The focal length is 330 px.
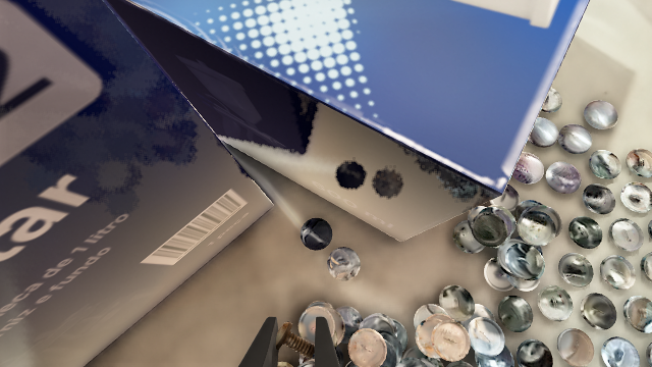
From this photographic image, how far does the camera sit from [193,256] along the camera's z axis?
178 mm

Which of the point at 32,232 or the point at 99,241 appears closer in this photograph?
the point at 32,232

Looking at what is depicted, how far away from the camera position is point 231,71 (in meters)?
0.107

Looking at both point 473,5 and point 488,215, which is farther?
point 488,215

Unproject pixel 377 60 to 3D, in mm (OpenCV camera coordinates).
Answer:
(15, -36, 95)

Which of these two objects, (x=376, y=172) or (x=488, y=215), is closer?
(x=376, y=172)

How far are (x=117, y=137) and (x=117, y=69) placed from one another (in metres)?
0.019

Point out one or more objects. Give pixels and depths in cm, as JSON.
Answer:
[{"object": "silver disc", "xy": [549, 302], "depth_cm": 19.5}, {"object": "small brass screw", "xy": [309, 349], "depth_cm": 11.2}]

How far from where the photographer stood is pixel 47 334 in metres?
0.130

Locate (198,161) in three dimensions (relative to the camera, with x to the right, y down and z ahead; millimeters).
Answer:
(-44, -8, 112)

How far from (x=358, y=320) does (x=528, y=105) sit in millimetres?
150

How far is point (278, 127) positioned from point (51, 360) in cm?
15.1

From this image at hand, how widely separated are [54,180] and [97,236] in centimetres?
3.4

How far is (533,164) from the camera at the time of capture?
214mm

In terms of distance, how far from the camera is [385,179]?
0.120 meters

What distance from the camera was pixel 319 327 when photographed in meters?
0.104

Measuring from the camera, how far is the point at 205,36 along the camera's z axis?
0.098 meters

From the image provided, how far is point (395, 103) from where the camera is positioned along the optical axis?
0.299 feet
